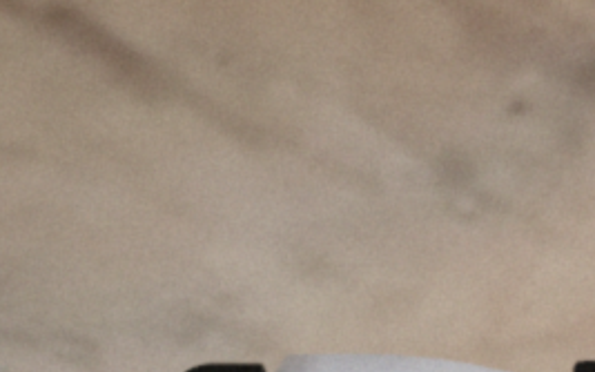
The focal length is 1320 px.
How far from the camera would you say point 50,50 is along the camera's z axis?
18.5cm

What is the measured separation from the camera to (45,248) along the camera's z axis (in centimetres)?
21.4

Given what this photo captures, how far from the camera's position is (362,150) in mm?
190

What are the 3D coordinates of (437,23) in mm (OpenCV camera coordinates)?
(18, -21, 173)

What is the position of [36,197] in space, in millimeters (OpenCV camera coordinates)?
(-39, 2, 206)

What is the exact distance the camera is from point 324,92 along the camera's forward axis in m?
0.184

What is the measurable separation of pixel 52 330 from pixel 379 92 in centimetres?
8.0

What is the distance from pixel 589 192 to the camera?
0.623ft

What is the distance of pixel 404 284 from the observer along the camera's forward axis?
8.23 inches

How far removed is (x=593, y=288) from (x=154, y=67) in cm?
7.6

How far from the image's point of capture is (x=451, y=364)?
0.121 meters

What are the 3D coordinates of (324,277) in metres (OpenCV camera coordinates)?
(0.004, 0.015, 0.211)

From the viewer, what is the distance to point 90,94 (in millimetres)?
190

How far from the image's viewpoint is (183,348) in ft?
0.748
